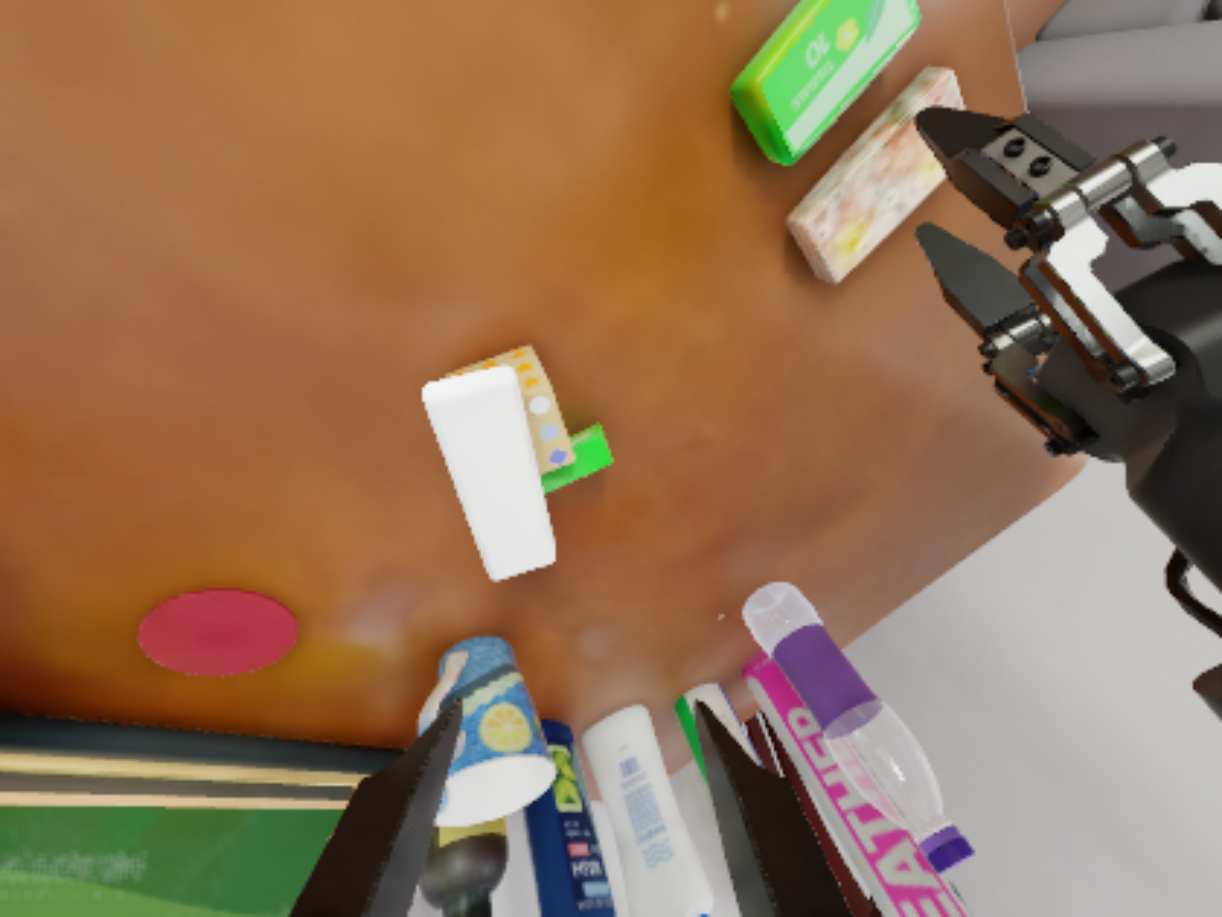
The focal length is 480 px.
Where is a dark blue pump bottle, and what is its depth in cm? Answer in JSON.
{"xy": [568, 816], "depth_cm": 43.8}
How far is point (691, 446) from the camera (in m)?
0.359
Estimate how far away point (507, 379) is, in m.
0.214
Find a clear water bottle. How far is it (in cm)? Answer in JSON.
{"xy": [868, 729], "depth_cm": 37.8}
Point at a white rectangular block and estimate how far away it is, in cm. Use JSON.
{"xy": [487, 458], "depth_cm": 23.1}
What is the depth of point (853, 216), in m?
0.273
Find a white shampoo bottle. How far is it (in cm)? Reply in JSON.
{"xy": [676, 912], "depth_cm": 41.8}
